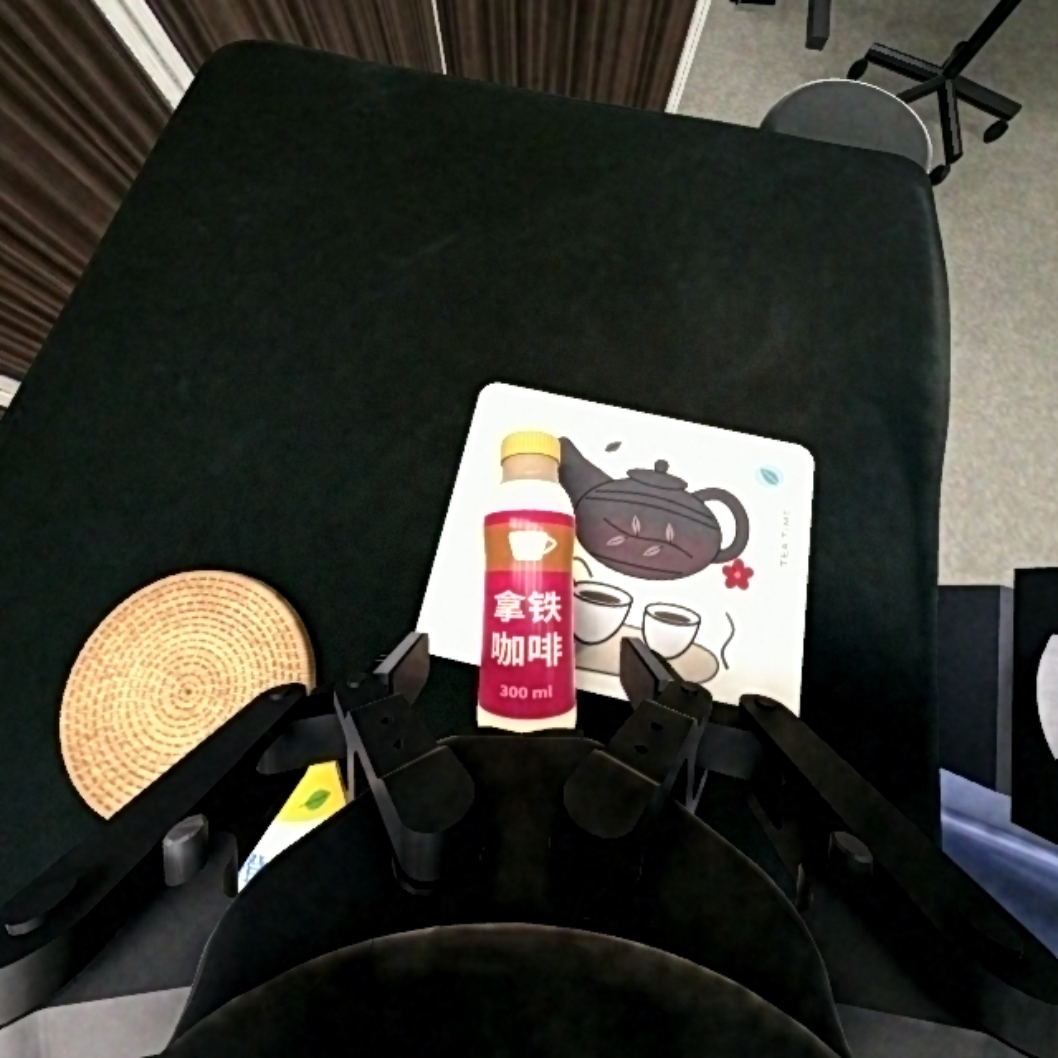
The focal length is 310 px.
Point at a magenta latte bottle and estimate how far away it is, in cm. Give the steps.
Pixel: (513, 571)
Endpoints: (484, 593), (573, 593)
Size in the image = 573 - 484 = 89 px
Physical size ≈ 5.1 cm
Depth = focal length × physical size / size in the image = 310 × 5.1 / 89 = 17.8 cm
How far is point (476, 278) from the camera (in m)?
0.27
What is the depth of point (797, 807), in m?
0.07
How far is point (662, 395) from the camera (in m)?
0.25
